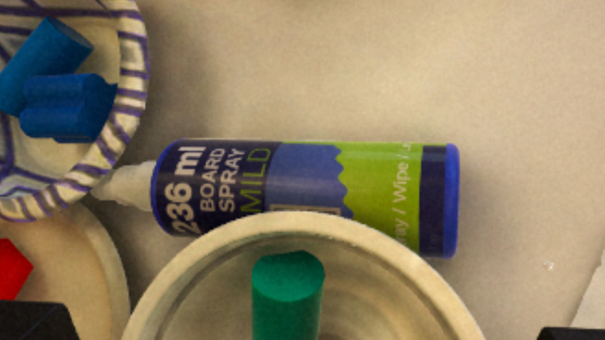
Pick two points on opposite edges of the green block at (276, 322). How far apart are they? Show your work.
True size ~ 2.7 cm
Opposite edges: (252, 322), (319, 322)
Size in the image = 319 - 252 = 67 px
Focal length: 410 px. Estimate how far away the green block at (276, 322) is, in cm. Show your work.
Distance from the camera = focal length * true size / size in the image = 410 * 2.7 / 67 = 16.5 cm
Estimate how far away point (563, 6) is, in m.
0.205
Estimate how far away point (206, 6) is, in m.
0.254
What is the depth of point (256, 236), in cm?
16.1
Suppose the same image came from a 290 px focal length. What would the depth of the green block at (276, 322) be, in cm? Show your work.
Distance from the camera = focal length * true size / size in the image = 290 * 2.7 / 67 = 11.7 cm
